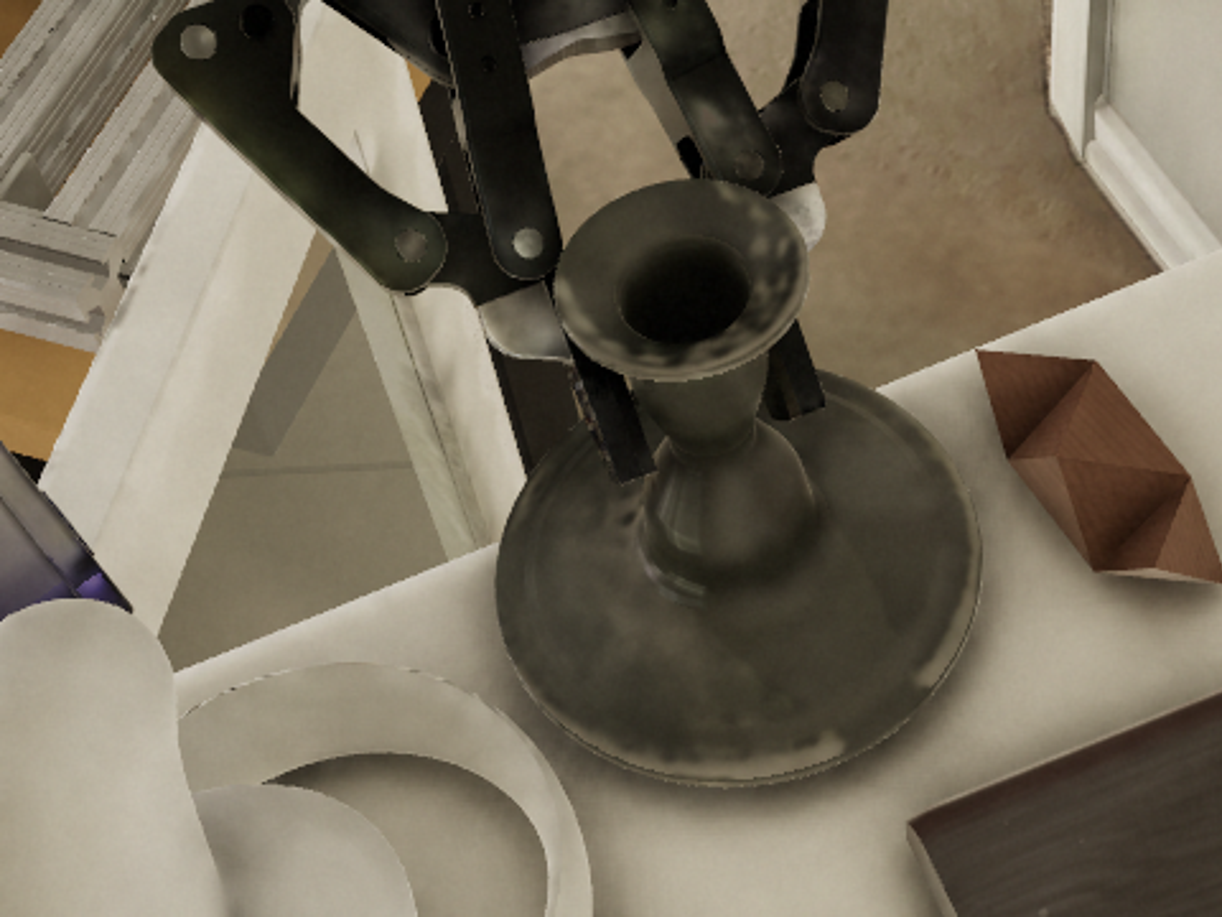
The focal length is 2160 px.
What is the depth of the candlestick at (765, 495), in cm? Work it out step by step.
Real size ~ 9.0 cm
Endpoints: (549, 450), (982, 540)
Size in pixels = sqrt((982 - 549)**2 + (540 - 450)**2) = 442 px
Distance = focal length * real size / size in pixels = 2160 * 9.0 / 442 = 44.0 cm
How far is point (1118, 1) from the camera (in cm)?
196.2
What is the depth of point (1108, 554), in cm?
42.4
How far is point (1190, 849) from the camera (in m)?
0.381
